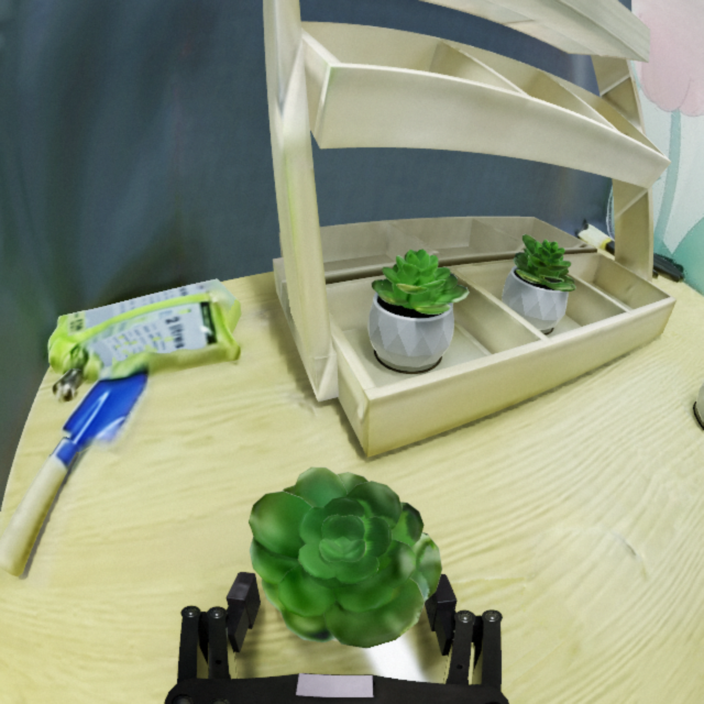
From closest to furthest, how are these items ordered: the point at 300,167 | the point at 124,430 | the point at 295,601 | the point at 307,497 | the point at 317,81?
the point at 295,601
the point at 307,497
the point at 317,81
the point at 300,167
the point at 124,430

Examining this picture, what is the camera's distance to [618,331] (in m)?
0.241

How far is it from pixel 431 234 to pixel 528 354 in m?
0.276

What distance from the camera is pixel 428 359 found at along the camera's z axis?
0.237 meters

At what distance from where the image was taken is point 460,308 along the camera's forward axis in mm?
296

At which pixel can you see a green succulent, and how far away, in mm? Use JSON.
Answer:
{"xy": [354, 571], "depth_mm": 85}

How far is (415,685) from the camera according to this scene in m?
0.062

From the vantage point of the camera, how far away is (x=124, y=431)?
207 mm

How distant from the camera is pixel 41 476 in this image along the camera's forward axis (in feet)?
0.503

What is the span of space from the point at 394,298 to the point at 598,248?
57.4cm

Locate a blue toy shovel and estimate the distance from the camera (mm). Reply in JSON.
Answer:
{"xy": [88, 425], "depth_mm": 204}

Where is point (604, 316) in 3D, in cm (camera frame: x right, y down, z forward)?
(24.3, -3.4, 27.1)

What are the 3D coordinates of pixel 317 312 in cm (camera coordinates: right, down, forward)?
(-2.0, -2.3, 20.3)

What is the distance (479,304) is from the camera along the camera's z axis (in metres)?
0.269

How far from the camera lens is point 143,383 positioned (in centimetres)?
24.3

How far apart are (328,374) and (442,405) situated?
0.074 metres

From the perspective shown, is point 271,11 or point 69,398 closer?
point 271,11

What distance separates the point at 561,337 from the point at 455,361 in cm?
8.4

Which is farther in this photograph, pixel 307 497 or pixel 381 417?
pixel 381 417
